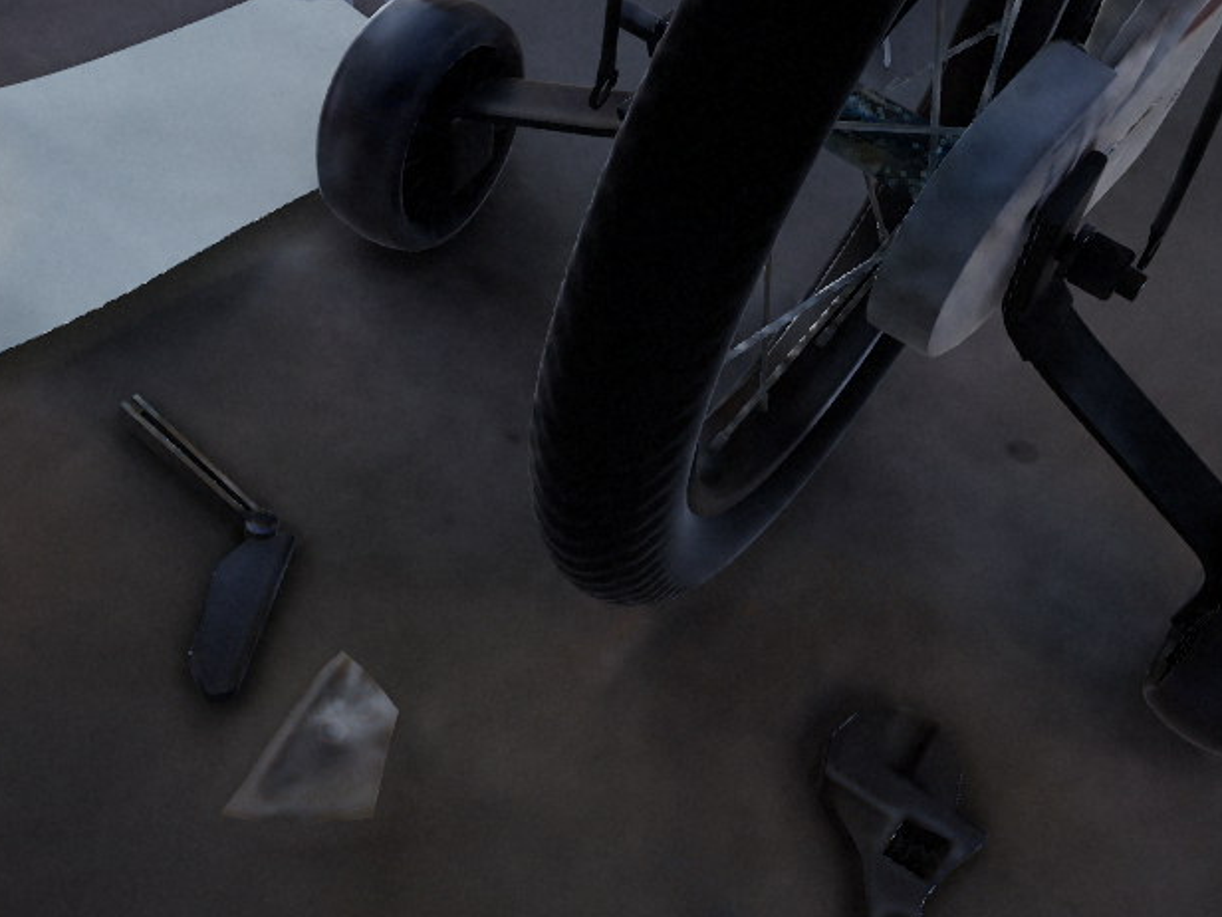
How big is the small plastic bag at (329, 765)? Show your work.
Actual size ≈ 5.8 cm
Opposite edges: (289, 825), (382, 690)
Apparent size = √((382 - 289)² + (825 - 690)²) = 164 px
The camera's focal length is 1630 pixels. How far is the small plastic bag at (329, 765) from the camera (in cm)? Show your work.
Distance from the camera = focal length · actual size / apparent size = 1630 · 5.8 / 164 = 57.6 cm
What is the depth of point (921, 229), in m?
0.472
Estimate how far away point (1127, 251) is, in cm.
49.1
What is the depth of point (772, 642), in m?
0.605
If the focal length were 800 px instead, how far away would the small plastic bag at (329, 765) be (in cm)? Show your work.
Distance from the camera = focal length · actual size / apparent size = 800 · 5.8 / 164 = 28.3 cm
